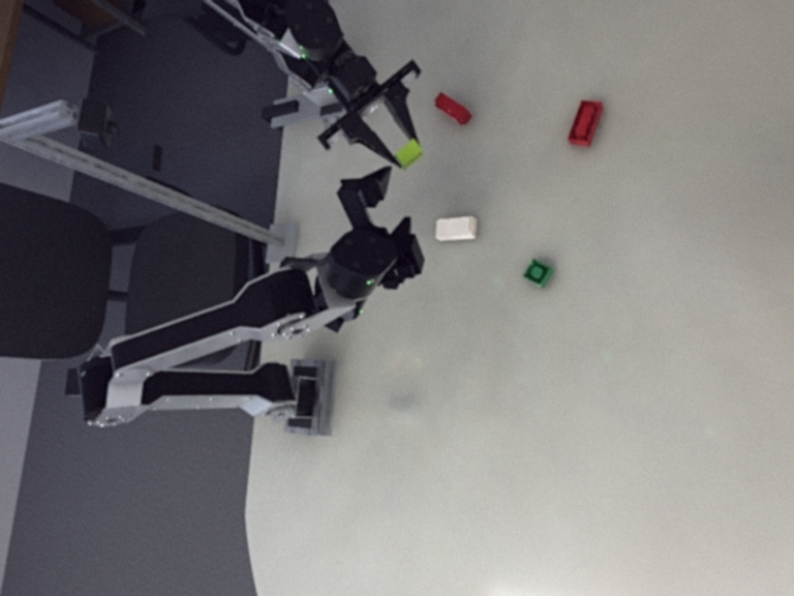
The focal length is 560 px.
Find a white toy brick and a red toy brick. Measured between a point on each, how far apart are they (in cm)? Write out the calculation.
White toy brick: pixel (467, 229), depth ≈ 89.8 cm
Red toy brick: pixel (461, 117), depth ≈ 94.4 cm
Gap in the image plane ≈ 19.4 cm
Depth gap = 94.4 - 89.8 = 4.6 cm
Straight-line distance = sqrt(gap in the image plane^2 + depth gap^2) = sqrt(19.4^2 + 4.6^2) = 19.9 cm
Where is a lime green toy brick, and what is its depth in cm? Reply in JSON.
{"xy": [405, 155], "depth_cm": 73.7}
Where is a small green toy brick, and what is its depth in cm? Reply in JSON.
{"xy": [542, 270], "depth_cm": 82.6}
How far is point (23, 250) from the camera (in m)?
1.51
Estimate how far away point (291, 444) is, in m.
1.02
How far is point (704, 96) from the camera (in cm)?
78.4
